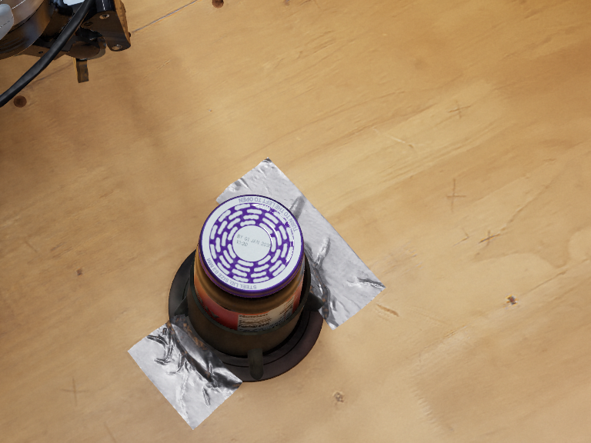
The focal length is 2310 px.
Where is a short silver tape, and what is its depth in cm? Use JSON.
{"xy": [192, 388], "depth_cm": 155.9}
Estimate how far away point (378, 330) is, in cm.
157.8
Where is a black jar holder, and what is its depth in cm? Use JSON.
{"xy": [280, 344], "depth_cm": 157.2}
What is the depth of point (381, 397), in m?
1.563
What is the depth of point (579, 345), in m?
1.581
